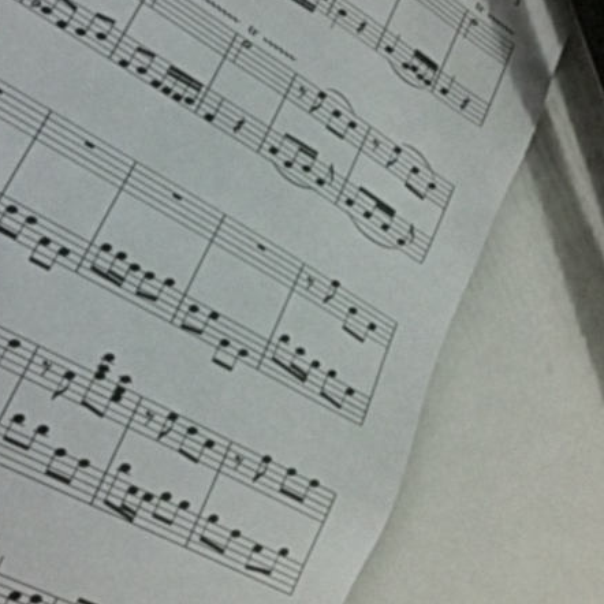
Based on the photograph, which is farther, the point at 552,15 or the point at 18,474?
the point at 552,15

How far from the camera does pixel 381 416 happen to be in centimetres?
25.1

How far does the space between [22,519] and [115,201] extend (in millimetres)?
67

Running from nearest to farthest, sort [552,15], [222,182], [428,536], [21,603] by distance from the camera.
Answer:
1. [21,603]
2. [222,182]
3. [428,536]
4. [552,15]

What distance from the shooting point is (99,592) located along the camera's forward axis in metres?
0.22

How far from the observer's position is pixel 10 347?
0.21 m

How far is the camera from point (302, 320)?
244mm

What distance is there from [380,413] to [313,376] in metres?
0.02

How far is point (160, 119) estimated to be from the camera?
231 millimetres

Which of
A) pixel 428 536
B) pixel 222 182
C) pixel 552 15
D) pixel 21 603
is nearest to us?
pixel 21 603

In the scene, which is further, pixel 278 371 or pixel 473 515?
pixel 473 515

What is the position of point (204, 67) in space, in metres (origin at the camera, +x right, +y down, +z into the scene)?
(-0.022, -0.053, 0.237)

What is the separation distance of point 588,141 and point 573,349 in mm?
60

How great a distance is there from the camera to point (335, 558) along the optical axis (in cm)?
24.3

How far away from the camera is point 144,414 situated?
225 millimetres

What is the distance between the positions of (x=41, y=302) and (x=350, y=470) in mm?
80

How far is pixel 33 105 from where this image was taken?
21.8cm

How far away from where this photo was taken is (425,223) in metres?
0.26

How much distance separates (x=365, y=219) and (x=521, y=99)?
0.06 meters

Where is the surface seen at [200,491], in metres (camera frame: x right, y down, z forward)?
(-0.022, 0.040, 0.229)

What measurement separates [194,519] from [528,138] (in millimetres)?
131

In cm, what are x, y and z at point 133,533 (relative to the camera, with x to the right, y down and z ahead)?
(-3.5, 4.7, 22.2)
